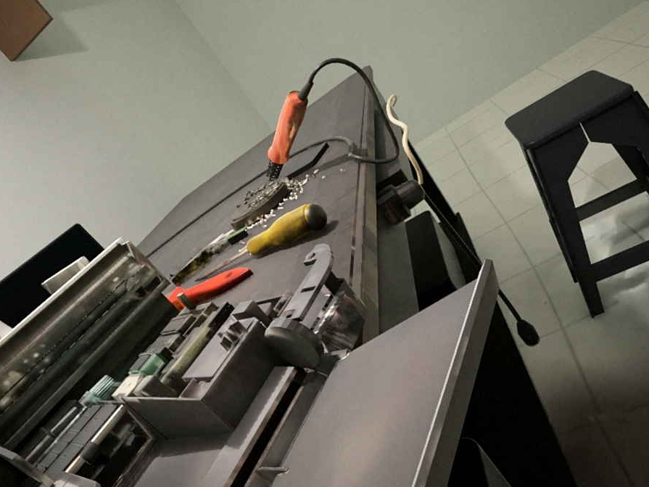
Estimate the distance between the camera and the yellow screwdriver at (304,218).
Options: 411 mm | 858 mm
411 mm
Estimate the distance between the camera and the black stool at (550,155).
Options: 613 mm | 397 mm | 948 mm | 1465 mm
948 mm
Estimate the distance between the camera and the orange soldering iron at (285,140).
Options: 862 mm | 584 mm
584 mm
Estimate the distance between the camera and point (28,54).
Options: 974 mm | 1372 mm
1372 mm
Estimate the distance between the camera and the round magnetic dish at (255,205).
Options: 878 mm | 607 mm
607 mm
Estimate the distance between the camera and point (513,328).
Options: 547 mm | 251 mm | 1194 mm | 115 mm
1194 mm
